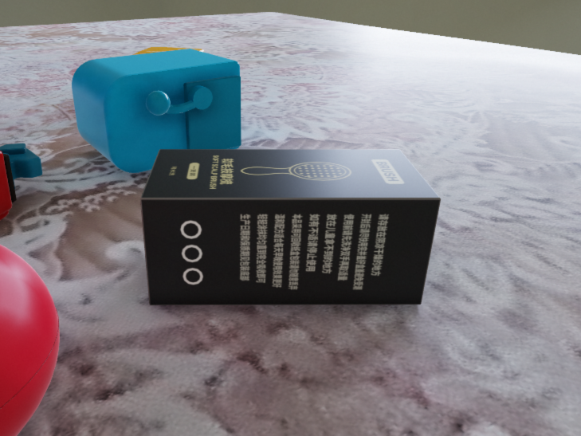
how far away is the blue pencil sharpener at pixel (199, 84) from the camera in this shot Close to 23.6 cm.
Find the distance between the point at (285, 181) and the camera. Around 14.8 cm.
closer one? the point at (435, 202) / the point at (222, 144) Pretty sure it's the point at (435, 202).
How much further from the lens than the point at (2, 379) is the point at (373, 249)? The gap is 6.5 cm.
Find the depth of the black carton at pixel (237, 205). It's about 13.8 cm away.
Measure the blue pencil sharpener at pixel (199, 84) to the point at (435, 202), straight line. It comes to 13.9 cm.
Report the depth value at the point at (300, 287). It's roughly 15.4 cm from the lens.
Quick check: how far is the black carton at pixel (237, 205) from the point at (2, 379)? Just about 7.1 cm.
